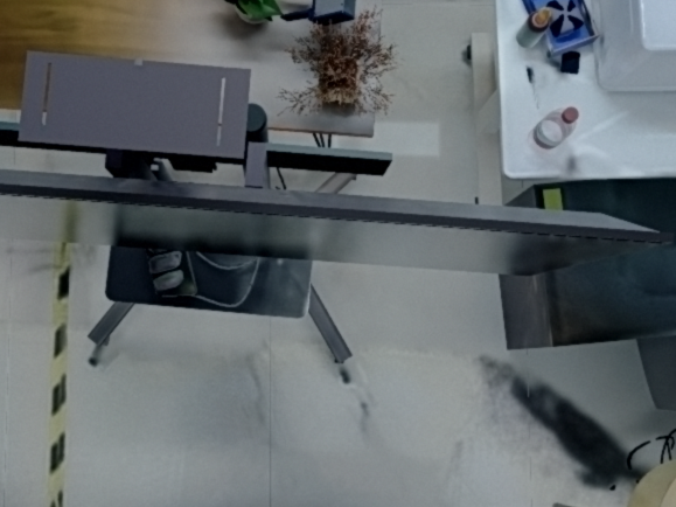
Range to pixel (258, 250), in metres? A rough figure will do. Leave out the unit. 1.7
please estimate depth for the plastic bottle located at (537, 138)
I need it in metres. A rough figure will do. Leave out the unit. 2.1
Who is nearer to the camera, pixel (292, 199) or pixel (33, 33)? pixel (292, 199)
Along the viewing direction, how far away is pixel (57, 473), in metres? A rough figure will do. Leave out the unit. 2.7
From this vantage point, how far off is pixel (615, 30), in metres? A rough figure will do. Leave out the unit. 2.1
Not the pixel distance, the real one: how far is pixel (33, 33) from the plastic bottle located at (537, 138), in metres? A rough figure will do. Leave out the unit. 1.2
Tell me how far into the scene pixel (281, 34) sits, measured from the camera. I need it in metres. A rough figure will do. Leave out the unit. 2.2
